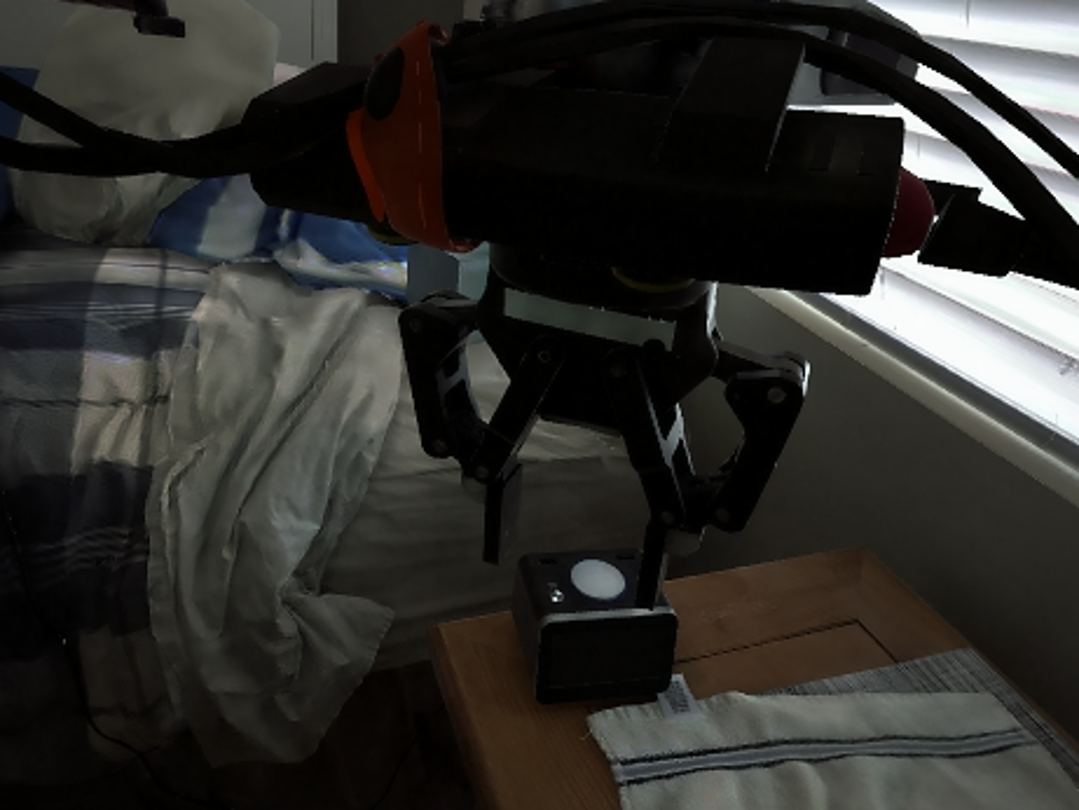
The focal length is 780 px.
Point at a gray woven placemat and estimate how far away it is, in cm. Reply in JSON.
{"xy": [958, 680], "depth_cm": 59.3}
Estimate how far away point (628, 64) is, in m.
0.188
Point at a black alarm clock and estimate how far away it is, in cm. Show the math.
Pixel: (565, 644)
Endpoints: (517, 631), (676, 615)
Size in the image = sqrt((676 - 517)^2 + (631 - 615)^2) = 160 px
Physical size ≈ 11.1 cm
Depth = focal length * physical size / size in the image = 780 * 11.1 / 160 = 54.1 cm
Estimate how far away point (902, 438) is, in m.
0.790
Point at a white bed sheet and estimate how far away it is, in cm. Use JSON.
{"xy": [328, 373], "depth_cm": 79.5}
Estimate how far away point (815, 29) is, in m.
0.209
